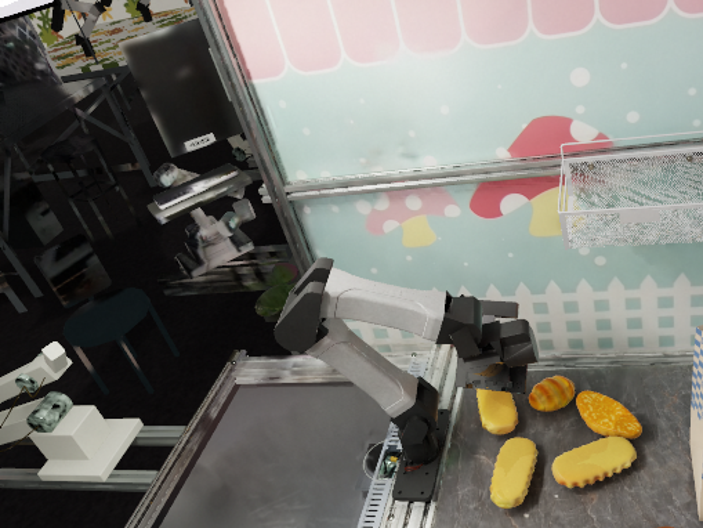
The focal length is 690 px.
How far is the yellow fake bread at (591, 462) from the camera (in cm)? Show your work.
Actual size ≈ 14.0 cm
Opposite edges: (555, 478), (632, 445)
Apparent size = sqrt((632 - 555)^2 + (478 - 445)^2) = 84 px
Depth = focal length * actual size / apparent size = 690 * 14.0 / 84 = 115.0 cm
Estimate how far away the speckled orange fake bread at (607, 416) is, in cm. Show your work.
Actual size ≈ 12.9 cm
Opposite edges: (576, 401), (640, 433)
Apparent size = sqrt((640 - 576)^2 + (433 - 401)^2) = 72 px
Depth = focal length * actual size / apparent size = 690 * 12.9 / 72 = 123.6 cm
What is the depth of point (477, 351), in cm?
104.1
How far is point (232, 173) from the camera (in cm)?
151.0
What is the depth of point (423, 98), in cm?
118.2
